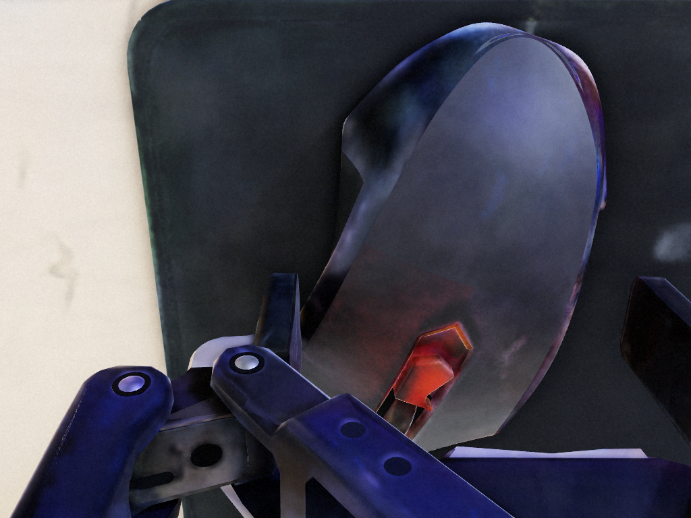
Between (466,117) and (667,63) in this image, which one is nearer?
(466,117)

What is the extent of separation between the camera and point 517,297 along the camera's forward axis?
5.70 inches

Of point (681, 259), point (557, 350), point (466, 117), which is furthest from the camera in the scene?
point (681, 259)

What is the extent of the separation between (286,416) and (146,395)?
23mm

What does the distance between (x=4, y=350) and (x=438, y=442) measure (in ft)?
0.426

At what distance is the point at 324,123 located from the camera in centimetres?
16.6

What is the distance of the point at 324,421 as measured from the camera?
91 mm

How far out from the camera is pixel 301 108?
16.4 cm

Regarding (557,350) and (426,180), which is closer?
(426,180)

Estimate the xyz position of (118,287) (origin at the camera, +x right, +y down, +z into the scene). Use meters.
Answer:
(-0.065, 0.008, 0.187)

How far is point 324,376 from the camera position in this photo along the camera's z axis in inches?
6.61

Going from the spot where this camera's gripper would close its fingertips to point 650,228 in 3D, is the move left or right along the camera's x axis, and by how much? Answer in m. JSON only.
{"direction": "right", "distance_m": 0.054}

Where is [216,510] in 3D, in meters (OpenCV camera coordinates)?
(-0.042, 0.082, 0.215)

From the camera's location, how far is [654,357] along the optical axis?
0.480 feet

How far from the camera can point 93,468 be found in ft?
0.289

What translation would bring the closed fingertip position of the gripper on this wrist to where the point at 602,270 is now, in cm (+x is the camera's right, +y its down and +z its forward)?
(4.3, -0.5, 1.3)

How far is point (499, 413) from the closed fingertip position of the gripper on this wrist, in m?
0.035

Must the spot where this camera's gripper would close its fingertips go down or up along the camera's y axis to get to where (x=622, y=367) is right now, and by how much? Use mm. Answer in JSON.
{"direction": "down", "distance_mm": 24}

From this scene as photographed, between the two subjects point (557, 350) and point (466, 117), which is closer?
point (466, 117)

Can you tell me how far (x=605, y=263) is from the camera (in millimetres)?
182

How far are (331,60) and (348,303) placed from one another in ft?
0.194

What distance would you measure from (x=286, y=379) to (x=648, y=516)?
0.056 meters

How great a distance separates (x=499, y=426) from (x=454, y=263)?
6.5cm

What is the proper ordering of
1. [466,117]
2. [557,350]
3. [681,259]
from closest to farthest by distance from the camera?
1. [466,117]
2. [557,350]
3. [681,259]

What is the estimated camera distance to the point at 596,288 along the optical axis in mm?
185

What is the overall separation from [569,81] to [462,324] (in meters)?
0.059

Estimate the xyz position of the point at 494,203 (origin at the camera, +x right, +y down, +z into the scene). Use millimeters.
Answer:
(31, -12, 137)
